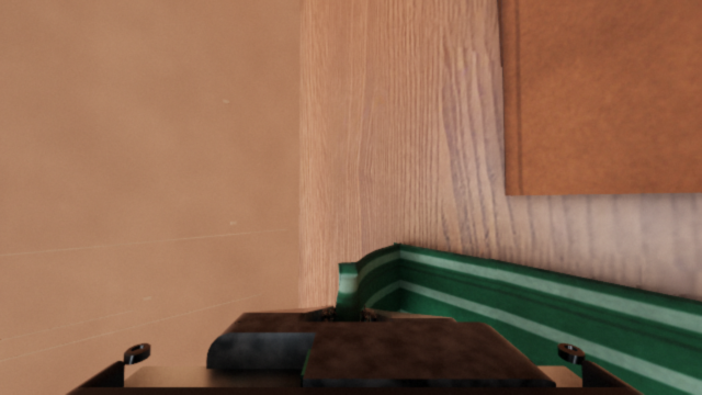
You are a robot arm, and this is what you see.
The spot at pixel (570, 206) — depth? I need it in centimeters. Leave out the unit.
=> 12.5
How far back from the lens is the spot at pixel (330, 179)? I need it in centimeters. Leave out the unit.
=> 30.8
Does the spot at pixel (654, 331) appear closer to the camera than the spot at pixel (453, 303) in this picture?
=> Yes
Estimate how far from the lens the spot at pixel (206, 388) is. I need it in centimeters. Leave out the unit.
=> 3.8
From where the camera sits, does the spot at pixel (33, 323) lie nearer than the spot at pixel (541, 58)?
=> No
